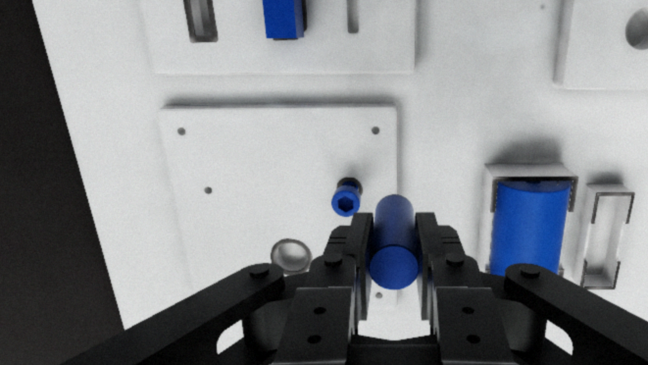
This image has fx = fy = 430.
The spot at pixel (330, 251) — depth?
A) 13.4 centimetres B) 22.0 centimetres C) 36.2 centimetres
A) 13.4 centimetres
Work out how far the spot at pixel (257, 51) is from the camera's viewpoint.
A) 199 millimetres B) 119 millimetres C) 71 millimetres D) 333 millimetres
A) 199 millimetres
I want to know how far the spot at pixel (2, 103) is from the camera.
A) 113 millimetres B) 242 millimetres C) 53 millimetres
B) 242 millimetres
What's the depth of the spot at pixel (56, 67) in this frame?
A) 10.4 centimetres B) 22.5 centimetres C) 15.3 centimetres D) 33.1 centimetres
B) 22.5 centimetres
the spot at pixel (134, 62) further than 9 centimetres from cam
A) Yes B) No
A) Yes
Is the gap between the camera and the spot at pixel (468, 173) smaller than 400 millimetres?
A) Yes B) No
A) Yes
